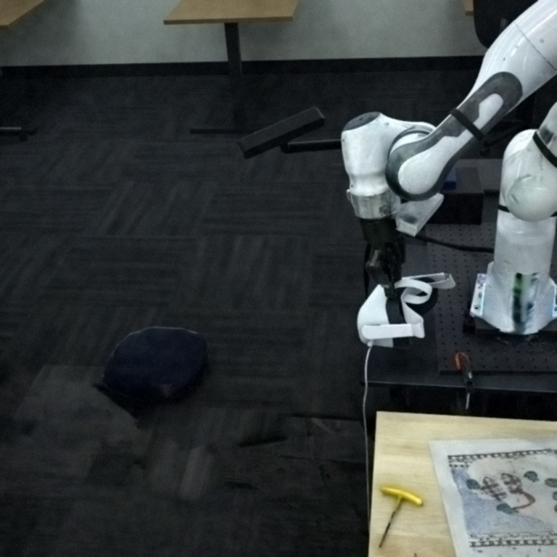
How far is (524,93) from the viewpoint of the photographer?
122.0 cm

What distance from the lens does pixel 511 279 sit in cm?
153.7

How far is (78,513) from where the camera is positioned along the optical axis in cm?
238.0

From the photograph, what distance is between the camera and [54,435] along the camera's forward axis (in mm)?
2675

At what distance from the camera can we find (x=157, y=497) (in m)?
2.415

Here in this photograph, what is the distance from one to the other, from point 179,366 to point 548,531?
175.2 centimetres

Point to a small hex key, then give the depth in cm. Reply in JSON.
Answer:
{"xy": [410, 497], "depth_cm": 126.0}

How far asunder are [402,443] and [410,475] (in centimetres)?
7.5

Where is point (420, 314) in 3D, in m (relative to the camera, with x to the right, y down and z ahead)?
(0.292, 0.074, 1.580)

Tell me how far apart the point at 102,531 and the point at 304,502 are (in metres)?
0.619

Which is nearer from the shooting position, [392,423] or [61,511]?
[392,423]

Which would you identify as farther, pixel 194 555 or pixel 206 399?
pixel 206 399

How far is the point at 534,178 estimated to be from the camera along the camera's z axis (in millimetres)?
1346

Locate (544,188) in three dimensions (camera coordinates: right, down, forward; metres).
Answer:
(0.465, -0.158, 1.343)

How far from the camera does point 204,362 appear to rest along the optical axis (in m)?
2.843

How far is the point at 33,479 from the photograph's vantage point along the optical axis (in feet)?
8.241

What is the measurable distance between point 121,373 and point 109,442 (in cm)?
25.4

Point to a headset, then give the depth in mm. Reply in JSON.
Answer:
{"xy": [380, 328], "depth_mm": 1462}

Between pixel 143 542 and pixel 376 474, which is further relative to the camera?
pixel 143 542
